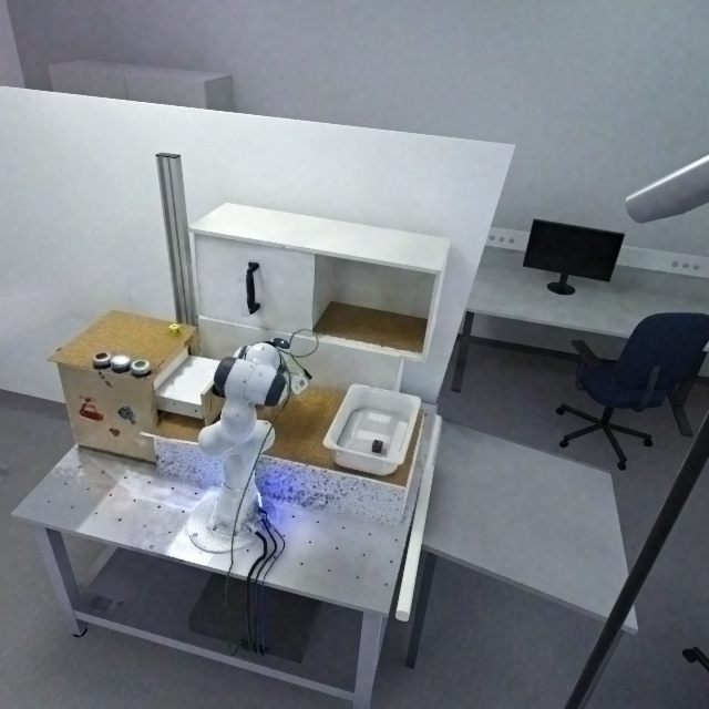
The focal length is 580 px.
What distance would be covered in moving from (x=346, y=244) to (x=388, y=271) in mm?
349

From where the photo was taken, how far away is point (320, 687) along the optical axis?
2234mm

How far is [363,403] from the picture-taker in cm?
238.9

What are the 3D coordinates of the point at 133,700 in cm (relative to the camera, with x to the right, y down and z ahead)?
(-88.9, 139.3, 232.3)

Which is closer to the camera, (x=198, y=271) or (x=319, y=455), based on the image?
(x=319, y=455)

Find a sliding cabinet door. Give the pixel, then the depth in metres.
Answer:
(285, 294), 2.324 metres

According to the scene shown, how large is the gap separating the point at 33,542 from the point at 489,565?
2304mm

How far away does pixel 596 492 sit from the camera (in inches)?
92.32

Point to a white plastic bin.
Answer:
(367, 409)

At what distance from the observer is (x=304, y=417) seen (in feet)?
7.64

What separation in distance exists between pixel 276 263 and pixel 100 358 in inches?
29.25

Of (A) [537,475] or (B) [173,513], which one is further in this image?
(A) [537,475]

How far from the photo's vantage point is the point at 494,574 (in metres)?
1.99

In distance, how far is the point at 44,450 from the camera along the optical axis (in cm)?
350.0

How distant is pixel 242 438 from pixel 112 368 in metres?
0.66

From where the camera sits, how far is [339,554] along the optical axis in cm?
200.7

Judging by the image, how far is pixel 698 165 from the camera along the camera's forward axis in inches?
22.58

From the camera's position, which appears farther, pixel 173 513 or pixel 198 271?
pixel 198 271

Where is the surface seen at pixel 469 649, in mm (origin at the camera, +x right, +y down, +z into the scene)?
(514, 1324, 2590)
